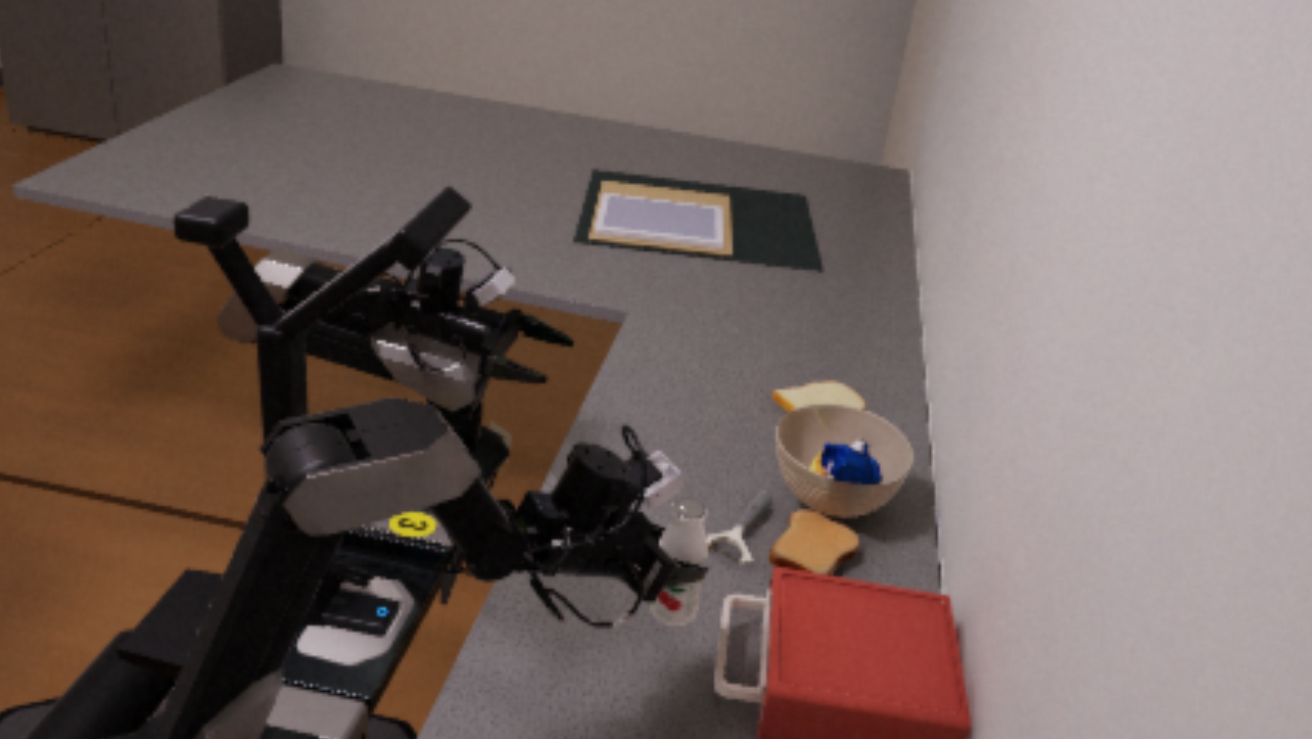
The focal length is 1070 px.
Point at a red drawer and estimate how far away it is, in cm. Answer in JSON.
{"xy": [908, 663], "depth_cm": 115.4}
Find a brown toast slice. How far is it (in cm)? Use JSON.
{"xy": [804, 550], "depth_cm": 138.3}
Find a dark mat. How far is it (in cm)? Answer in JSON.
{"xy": [761, 231], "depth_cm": 236.8}
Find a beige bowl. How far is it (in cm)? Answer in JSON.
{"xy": [798, 455], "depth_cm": 156.3}
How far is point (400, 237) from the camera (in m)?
0.96
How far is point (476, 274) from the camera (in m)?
2.01
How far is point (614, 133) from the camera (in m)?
2.85
